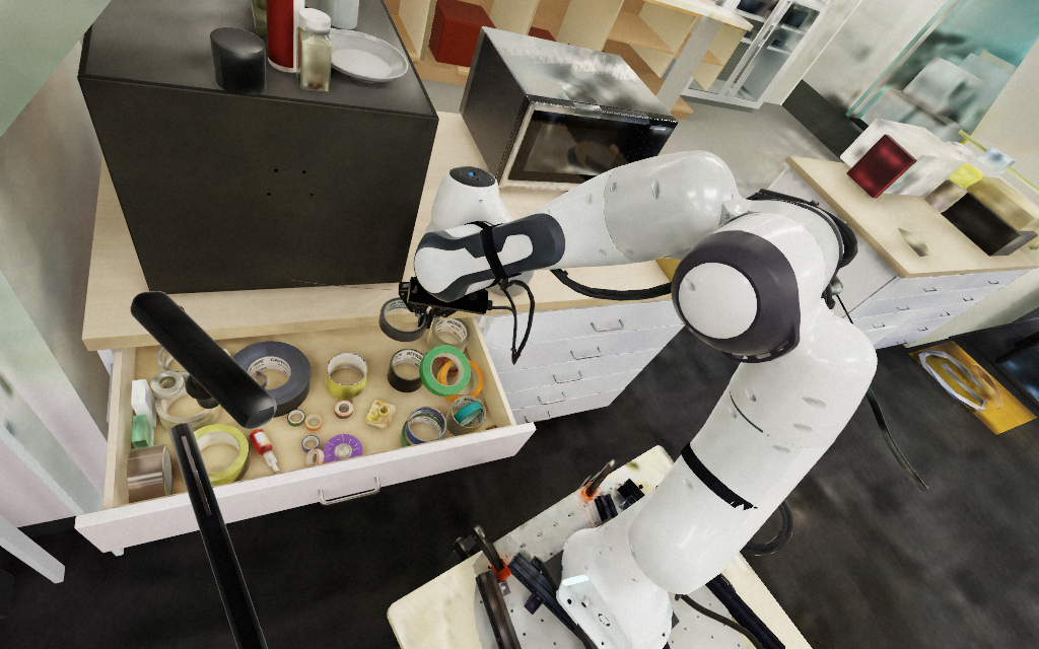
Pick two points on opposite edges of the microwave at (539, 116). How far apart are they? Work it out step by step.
True size ~ 64.1 cm
Edges: (461, 100), (664, 144)
Apparent size = sqrt((664 - 461)**2 + (144 - 100)**2) = 208 px
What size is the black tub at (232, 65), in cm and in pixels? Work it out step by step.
True size ~ 8.3 cm
Edges: (237, 28), (237, 94)
Apparent size = 94 - 28 = 66 px
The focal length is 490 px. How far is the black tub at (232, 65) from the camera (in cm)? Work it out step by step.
Distance from the camera = focal length * true size / apparent size = 490 * 8.3 / 66 = 61.6 cm
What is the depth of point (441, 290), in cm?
67.2
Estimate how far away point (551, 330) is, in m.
1.36
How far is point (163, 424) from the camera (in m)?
0.90
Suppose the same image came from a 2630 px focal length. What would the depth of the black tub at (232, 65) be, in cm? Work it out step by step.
Distance from the camera = focal length * true size / apparent size = 2630 * 8.3 / 66 = 330.7 cm
